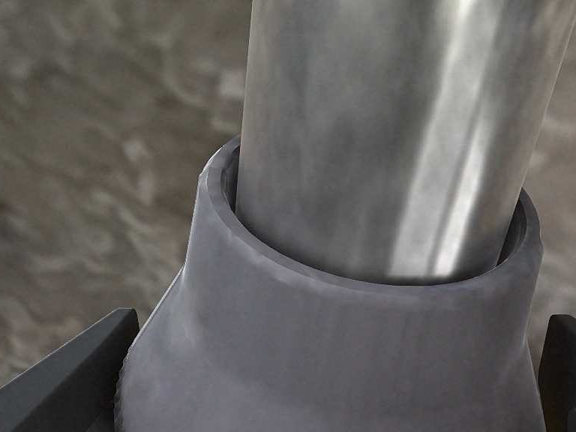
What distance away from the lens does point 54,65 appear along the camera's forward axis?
0.142 metres

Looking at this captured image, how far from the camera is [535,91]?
0.215 feet

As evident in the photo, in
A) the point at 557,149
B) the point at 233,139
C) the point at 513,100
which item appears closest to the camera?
the point at 513,100

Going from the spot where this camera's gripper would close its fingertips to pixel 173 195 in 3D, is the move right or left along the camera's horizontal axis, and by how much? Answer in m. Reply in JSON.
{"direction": "left", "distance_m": 0.032}

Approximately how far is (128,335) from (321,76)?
0.064m

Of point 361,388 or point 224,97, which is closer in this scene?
point 361,388

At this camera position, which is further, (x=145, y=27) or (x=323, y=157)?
(x=145, y=27)

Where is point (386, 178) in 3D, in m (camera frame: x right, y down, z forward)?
(0.009, -0.003, 0.066)

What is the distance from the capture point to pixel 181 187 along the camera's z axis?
5.98 inches

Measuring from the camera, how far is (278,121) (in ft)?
0.227

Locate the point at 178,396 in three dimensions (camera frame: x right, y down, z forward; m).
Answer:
(-0.012, 0.020, 0.084)

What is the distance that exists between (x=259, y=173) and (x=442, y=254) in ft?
0.065

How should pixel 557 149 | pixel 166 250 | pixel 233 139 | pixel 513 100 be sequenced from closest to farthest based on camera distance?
1. pixel 513 100
2. pixel 233 139
3. pixel 557 149
4. pixel 166 250

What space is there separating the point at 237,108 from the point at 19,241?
6.3 centimetres

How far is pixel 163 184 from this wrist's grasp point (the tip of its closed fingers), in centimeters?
5.4

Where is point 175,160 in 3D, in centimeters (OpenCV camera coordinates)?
(-2.2, -1.1, 14.9)

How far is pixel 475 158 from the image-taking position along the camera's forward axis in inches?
2.60

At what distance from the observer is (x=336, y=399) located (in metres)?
0.074

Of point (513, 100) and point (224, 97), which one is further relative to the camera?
point (224, 97)

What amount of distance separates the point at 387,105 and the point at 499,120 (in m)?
0.010

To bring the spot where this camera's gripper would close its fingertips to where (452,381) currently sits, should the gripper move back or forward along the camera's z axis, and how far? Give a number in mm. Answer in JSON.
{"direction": "back", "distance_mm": 44}

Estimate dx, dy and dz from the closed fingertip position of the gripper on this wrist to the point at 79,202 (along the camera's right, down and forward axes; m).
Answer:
(-0.053, -0.023, 0.039)

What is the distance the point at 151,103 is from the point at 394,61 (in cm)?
9.0

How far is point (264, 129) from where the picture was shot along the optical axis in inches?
2.82

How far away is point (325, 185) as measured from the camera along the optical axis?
0.224 ft

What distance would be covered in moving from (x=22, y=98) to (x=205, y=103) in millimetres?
37

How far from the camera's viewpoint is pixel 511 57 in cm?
6.1
